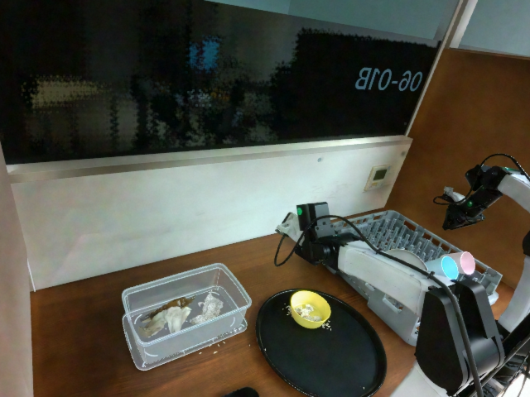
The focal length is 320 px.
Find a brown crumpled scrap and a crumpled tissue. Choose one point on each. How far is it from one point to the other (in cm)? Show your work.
Brown crumpled scrap: at (181, 300), depth ≈ 90.4 cm
Crumpled tissue: at (209, 303), depth ≈ 93.6 cm
Offset across the image ≈ 7.9 cm
Depth offset = 93.6 − 90.4 = 3.2 cm
Total distance = √(offset across the image² + depth offset²) = √(7.9² + 3.2²) = 8.5 cm
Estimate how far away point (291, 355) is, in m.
0.847
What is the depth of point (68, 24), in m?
0.708
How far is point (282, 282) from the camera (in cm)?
109.4
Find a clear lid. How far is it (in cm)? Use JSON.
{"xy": [137, 360], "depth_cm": 78.7}
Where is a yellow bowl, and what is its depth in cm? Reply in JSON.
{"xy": [316, 301], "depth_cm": 99.4}
